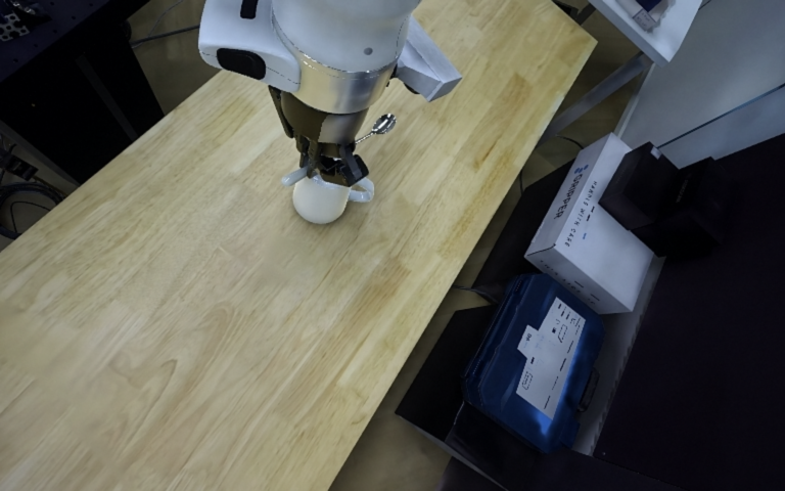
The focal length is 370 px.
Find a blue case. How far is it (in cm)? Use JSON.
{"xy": [547, 381], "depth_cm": 88.3}
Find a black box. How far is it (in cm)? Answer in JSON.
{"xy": [694, 223], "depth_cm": 84.2}
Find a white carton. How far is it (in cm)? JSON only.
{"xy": [572, 257], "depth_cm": 89.2}
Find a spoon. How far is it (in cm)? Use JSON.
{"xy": [380, 125], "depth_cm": 49.8}
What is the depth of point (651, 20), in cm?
88.5
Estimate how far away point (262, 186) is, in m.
0.576
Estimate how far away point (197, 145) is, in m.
0.563
